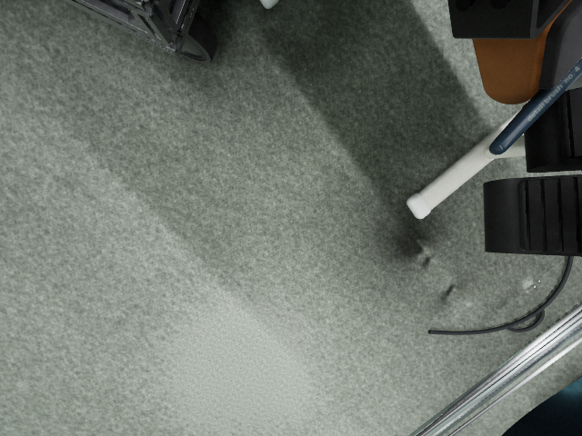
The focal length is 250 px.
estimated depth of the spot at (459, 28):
0.07 meters.
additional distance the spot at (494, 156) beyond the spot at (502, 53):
0.63 meters.
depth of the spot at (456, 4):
0.06 meters.
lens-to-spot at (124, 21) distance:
0.35 meters.
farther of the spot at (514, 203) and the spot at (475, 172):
The spot at (475, 172).
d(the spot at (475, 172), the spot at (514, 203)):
0.81 meters.
